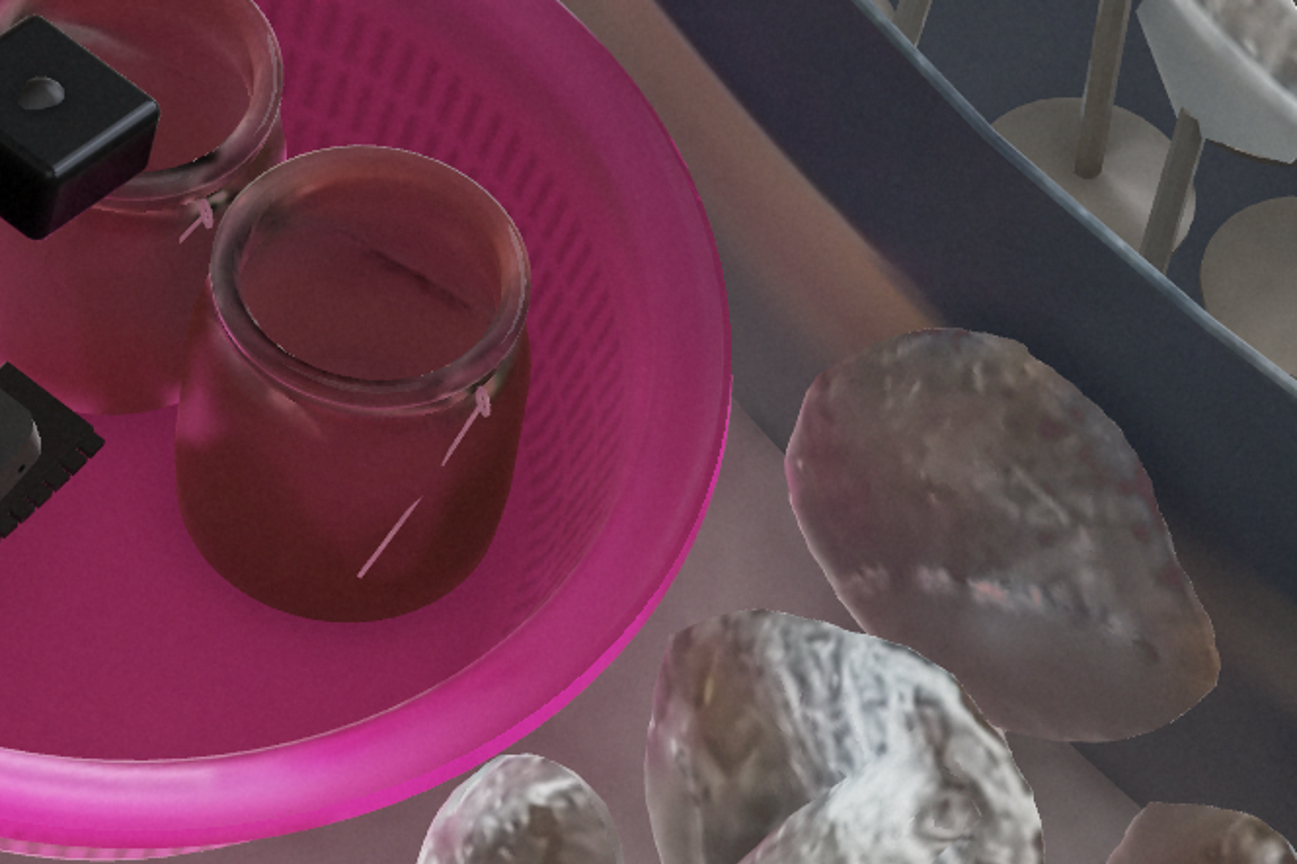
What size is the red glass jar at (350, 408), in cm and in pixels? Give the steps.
True span: about 11.9 cm
Edges: (321, 620), (388, 148)
Apparent span = sqrt((388 - 321)^2 + (620 - 148)^2) = 477 px
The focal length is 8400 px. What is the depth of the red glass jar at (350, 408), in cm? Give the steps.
Depth = focal length * true span / apparent span = 8400 * 11.9 / 477 = 209.6 cm
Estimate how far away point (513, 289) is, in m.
2.035
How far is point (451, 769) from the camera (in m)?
1.977
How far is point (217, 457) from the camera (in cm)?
205.9
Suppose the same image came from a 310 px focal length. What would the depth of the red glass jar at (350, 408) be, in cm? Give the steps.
Depth = focal length * true span / apparent span = 310 * 11.9 / 477 = 7.7 cm
